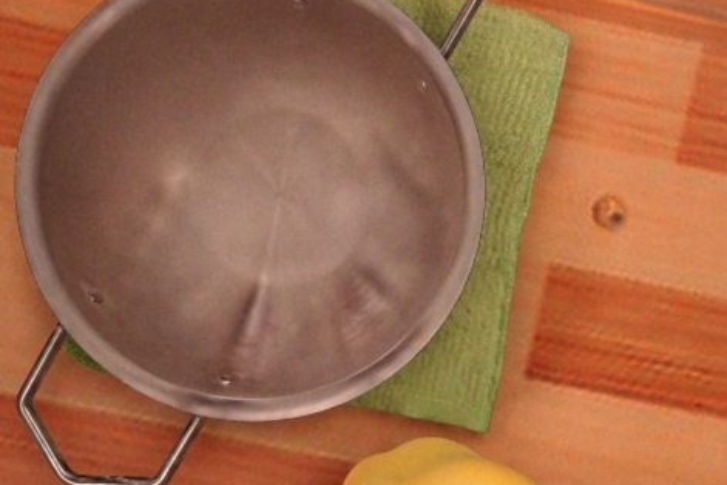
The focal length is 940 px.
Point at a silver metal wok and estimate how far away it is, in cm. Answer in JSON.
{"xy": [189, 243], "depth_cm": 22.4}
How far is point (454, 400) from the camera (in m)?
0.230
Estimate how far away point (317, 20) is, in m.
0.208
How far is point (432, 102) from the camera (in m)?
0.204
